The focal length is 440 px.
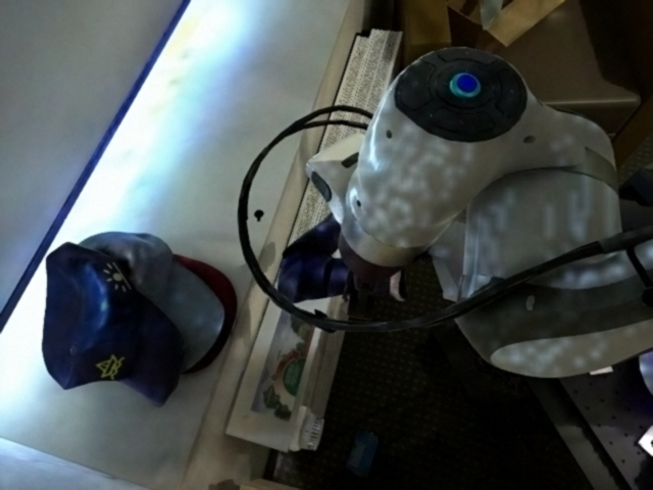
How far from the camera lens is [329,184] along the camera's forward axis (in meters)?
0.376

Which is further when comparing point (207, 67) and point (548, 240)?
point (207, 67)

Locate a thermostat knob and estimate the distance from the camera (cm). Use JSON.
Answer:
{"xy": [305, 442], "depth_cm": 80.5}

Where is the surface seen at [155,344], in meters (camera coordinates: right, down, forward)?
(-0.241, 0.140, 0.615)

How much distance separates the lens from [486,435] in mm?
1312

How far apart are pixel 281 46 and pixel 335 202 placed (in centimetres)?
72.0

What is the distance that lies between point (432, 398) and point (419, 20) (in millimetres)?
1079

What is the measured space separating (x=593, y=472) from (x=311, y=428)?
448mm

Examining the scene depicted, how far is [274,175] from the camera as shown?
2.718 ft

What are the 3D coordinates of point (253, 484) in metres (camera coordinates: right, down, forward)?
(-0.125, 0.411, 0.750)

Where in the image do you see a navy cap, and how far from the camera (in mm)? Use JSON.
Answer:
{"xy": [144, 357], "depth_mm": 616}

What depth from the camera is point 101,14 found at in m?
0.770

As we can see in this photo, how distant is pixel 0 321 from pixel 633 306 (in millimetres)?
832

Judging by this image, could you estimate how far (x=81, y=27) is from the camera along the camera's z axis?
735 mm

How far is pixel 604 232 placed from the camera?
0.253 metres

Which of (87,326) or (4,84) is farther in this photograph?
(4,84)

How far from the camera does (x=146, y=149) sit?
882mm

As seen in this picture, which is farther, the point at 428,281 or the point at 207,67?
the point at 428,281

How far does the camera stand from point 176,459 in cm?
64.0
